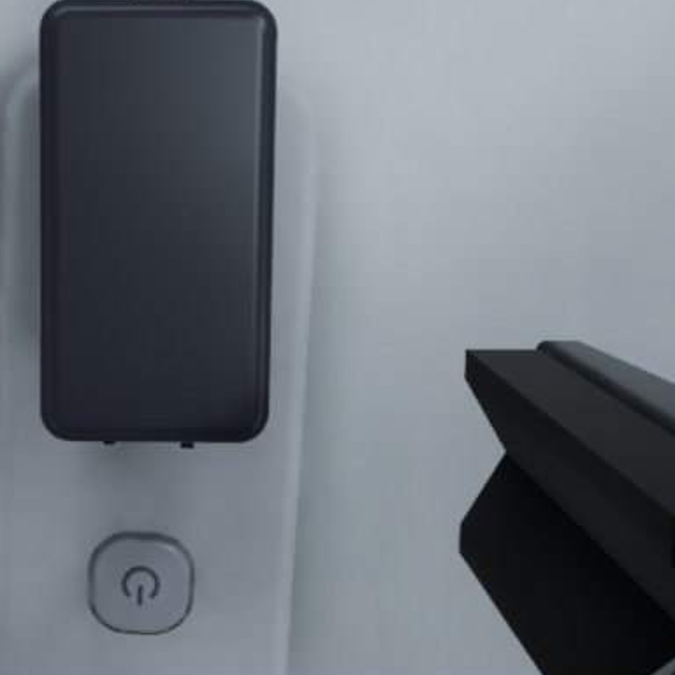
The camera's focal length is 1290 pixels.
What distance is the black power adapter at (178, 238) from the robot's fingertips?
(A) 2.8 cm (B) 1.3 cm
A
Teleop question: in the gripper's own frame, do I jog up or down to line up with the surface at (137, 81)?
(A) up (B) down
A
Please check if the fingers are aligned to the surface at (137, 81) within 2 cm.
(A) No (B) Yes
A
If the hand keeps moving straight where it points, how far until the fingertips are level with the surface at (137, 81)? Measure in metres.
0.020 m.
